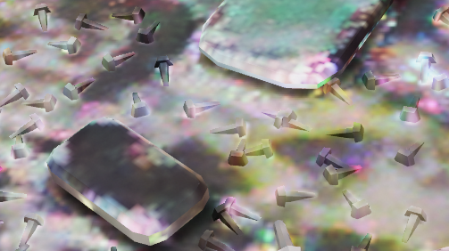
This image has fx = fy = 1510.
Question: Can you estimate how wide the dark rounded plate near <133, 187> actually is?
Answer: roughly 1.3 cm

